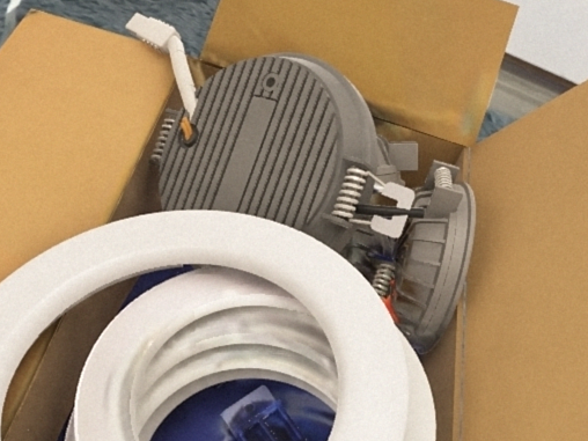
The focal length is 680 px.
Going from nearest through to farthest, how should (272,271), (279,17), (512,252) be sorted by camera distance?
(272,271), (512,252), (279,17)

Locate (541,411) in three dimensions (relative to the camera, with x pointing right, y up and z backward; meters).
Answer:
(0.089, -0.068, -0.229)

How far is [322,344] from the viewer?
264 millimetres

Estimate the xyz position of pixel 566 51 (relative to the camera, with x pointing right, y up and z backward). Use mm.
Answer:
(422, 262, -1041)

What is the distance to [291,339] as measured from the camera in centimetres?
26.5

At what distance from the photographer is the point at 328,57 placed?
36.6 cm

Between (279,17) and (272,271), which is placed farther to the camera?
(279,17)

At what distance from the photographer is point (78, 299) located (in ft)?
0.814

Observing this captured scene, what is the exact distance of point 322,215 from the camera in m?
0.277

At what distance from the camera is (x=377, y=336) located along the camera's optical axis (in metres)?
0.224

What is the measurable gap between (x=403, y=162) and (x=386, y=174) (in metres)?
0.015

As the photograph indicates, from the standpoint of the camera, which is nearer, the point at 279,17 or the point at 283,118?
the point at 283,118

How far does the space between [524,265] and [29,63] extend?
0.243m

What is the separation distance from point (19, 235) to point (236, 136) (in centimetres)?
9.5

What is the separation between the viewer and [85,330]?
0.961ft

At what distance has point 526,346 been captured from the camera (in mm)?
253

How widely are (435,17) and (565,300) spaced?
0.175 m

